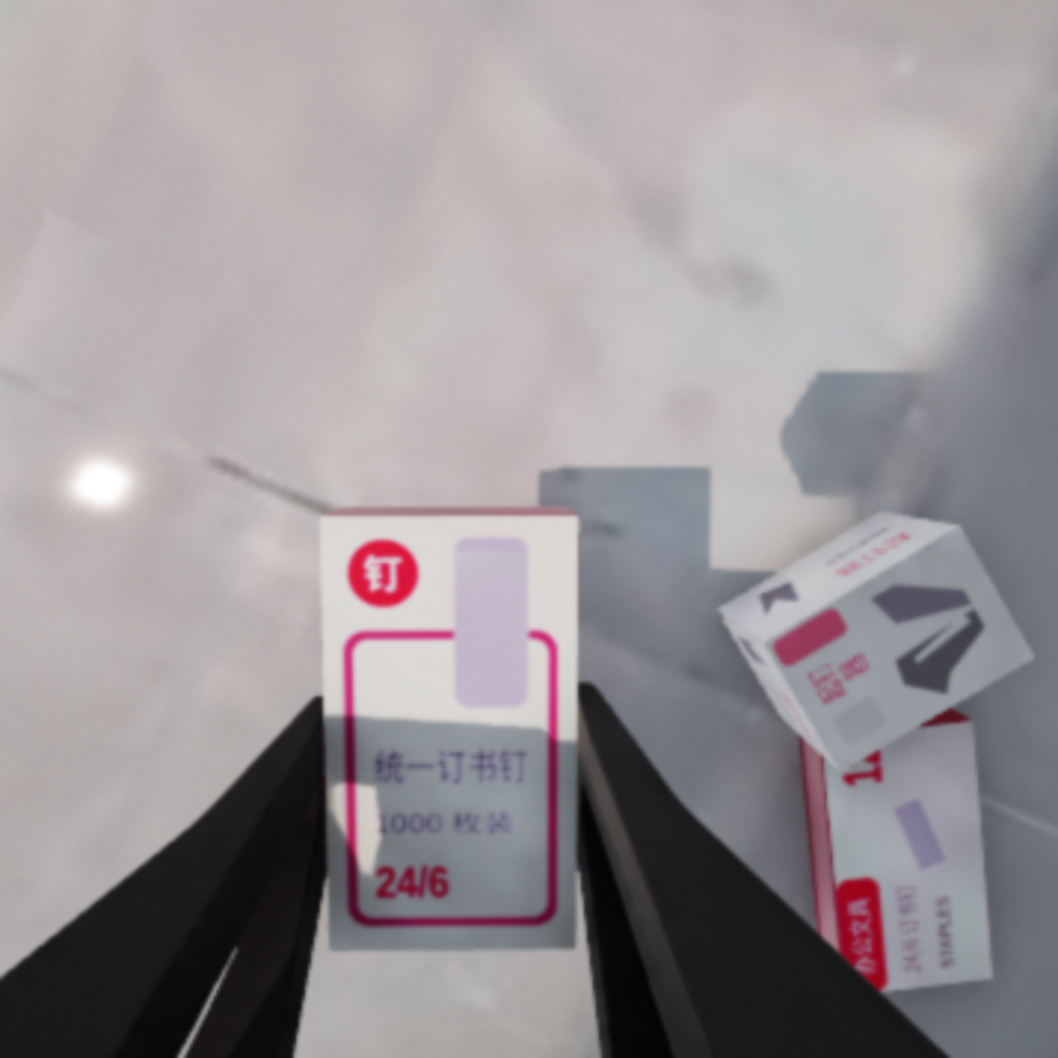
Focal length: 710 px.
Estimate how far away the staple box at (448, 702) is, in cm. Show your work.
Actual span: about 6.8 cm
Edge pixels: (448, 506), (448, 950)
Span in pixels = 950 - 506 = 444 px
Depth = focal length * actual span / span in pixels = 710 * 6.8 / 444 = 10.9 cm
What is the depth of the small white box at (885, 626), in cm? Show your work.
Actual span: about 5.6 cm
Edge pixels: (768, 696), (983, 569)
Span in pixels = sqrt((983 - 768)^2 + (696 - 569)^2) = 250 px
Depth = focal length * actual span / span in pixels = 710 * 5.6 / 250 = 15.9 cm
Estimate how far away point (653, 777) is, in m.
0.084
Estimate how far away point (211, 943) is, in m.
0.068
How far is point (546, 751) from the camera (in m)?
0.106
